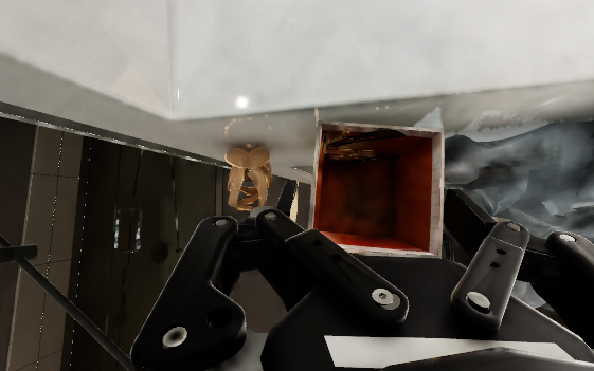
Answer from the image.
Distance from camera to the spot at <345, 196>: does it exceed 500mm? No
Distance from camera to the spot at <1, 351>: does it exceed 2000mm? No
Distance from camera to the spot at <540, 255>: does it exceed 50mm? Yes
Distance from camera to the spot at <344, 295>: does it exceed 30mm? Yes
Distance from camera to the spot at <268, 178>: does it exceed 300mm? No
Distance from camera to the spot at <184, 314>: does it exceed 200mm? No
